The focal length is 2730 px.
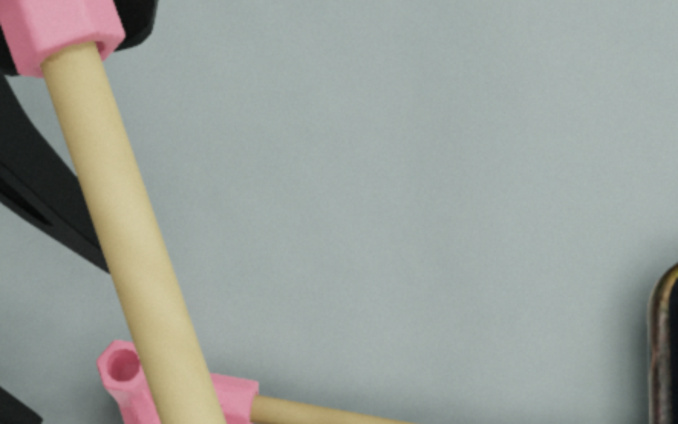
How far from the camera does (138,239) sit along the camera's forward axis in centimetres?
21.3

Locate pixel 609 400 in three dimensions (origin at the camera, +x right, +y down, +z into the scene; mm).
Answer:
(47, 33, 475)

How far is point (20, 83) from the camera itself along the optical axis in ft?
1.58

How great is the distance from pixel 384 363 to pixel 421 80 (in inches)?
2.08

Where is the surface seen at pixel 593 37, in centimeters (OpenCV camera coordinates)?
(4.6, -3.2, 49.4)

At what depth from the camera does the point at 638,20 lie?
49.6 cm

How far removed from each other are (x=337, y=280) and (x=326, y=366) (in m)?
0.02

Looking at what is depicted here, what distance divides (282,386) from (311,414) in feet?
0.04

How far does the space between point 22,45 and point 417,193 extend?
10.57 inches

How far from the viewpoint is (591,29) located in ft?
1.62

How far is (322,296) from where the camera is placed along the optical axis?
0.48 meters

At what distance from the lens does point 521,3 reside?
49.5 cm

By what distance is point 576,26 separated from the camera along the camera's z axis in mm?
495

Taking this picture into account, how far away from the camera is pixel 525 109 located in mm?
489

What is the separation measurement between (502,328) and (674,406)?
33 millimetres

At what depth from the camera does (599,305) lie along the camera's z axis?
480 millimetres

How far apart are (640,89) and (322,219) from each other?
6.3 cm

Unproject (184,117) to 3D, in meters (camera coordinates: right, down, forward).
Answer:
(-0.027, -0.017, 0.483)
